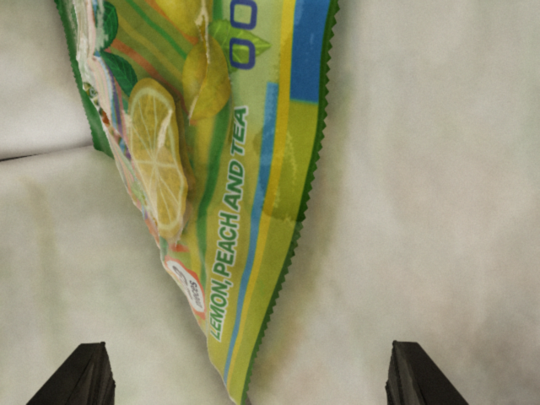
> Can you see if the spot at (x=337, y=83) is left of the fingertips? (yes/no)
No
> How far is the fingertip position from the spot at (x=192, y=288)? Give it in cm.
The gap is 5.9 cm.
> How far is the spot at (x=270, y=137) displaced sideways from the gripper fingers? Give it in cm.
Just about 0.4 cm right.
